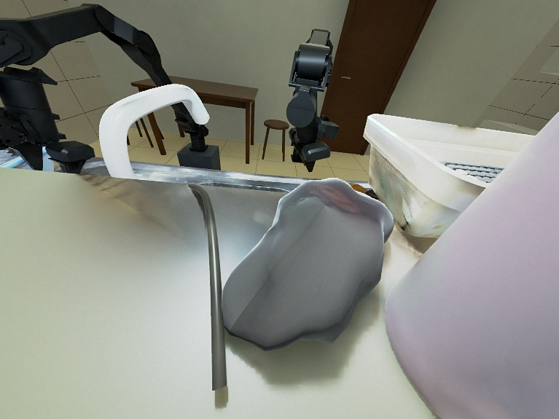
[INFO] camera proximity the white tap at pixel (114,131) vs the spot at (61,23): The white tap at pixel (114,131).
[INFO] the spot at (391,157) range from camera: 4.0 inches.
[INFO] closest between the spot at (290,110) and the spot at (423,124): The spot at (423,124).
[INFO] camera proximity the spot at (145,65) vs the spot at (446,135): The spot at (446,135).
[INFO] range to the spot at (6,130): 12.2 inches.
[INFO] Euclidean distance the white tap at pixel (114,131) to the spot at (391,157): 9.2 inches.
